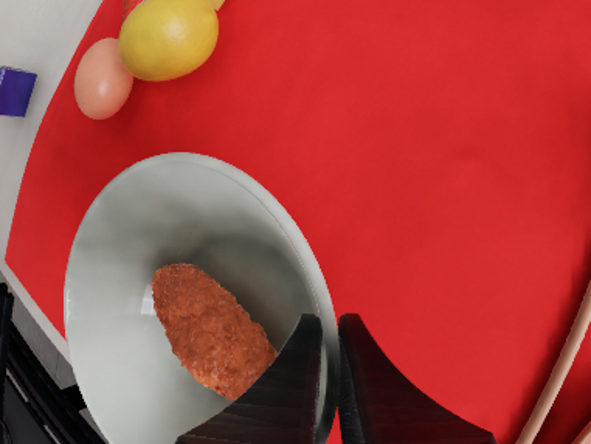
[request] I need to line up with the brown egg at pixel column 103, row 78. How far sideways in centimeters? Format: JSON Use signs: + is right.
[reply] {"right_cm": -14.0}
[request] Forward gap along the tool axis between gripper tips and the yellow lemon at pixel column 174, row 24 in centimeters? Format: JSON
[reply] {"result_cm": 10.7}
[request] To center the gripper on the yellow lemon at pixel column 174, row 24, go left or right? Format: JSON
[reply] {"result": "left"}
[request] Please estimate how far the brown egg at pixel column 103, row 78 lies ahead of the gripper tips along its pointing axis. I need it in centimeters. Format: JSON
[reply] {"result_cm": 13.4}
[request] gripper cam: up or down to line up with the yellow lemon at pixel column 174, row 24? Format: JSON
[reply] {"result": "up"}
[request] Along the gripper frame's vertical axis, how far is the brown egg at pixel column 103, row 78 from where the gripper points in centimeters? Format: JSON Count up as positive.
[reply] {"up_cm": 9.5}
